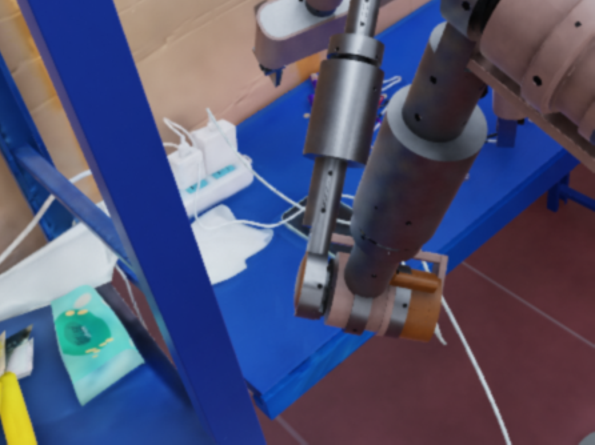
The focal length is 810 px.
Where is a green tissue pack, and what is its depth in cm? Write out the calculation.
Location: (103, 339)
Opposite edges: (61, 356), (120, 322)
Size in pixels = √((120 - 61)² + (356 - 322)²) = 68 px
Physical size ≈ 7.6 cm
Depth = focal length × physical size / size in pixels = 810 × 7.6 / 68 = 90.5 cm
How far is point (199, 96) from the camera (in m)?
1.17
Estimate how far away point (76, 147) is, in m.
1.06
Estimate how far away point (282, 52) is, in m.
0.90
